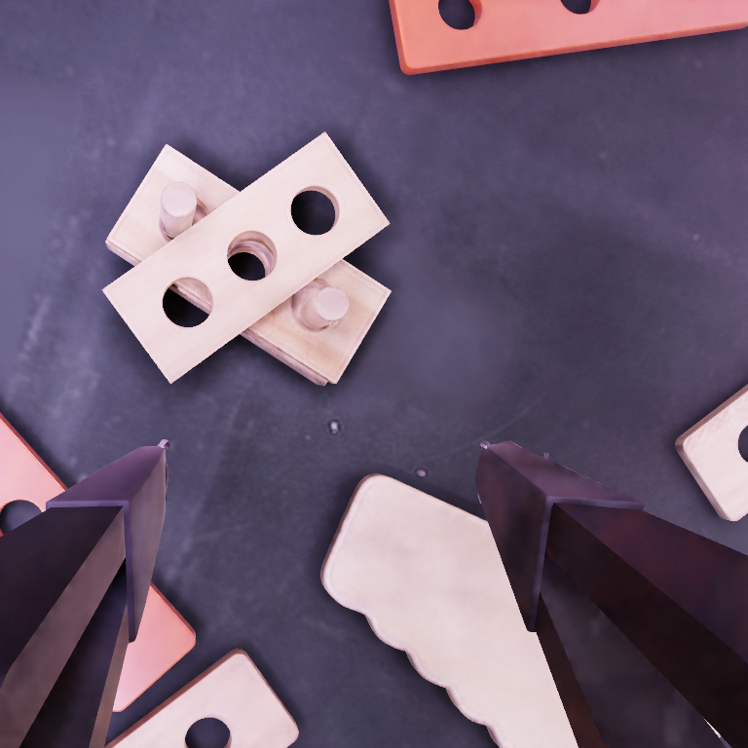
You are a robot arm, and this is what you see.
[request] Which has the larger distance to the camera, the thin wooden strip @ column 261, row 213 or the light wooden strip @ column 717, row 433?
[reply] The light wooden strip
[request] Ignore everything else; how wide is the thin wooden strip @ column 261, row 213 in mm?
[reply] 28 mm
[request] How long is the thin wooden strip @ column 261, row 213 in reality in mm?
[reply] 69 mm
